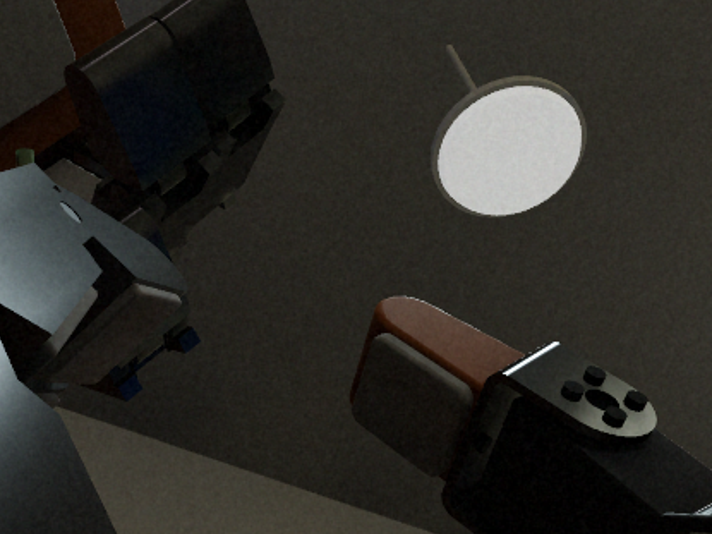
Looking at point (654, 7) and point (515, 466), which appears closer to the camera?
point (515, 466)

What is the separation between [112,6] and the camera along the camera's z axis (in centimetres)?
34.9

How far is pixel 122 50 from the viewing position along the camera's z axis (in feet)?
0.823

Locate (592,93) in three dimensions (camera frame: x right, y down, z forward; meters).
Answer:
(0.424, -0.311, 1.723)

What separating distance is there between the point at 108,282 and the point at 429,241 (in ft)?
5.620

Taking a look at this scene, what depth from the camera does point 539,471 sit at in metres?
0.170

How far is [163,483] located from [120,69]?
1.863m

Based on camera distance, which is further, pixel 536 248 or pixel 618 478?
pixel 536 248

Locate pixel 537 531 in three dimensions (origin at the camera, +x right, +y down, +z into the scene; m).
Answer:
(0.034, 0.049, 0.173)

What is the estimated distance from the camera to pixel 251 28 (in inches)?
11.28

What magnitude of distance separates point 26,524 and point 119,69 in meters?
0.194

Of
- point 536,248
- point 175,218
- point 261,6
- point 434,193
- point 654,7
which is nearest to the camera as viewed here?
point 175,218

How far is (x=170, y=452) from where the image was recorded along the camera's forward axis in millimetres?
2081

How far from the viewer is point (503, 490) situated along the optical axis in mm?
178

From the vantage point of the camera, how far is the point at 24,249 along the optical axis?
12.3 cm

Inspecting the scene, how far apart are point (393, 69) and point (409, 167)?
8.02 inches

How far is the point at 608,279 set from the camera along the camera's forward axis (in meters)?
2.003

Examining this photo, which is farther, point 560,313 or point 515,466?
point 560,313

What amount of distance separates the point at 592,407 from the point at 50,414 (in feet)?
0.347

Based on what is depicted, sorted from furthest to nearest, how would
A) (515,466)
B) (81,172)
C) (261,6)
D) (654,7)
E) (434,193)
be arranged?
(434,193)
(654,7)
(261,6)
(81,172)
(515,466)

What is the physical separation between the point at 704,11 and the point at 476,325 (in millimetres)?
748

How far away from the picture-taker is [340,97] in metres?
1.639

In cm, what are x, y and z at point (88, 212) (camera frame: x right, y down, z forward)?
(-5.0, -1.0, 16.9)
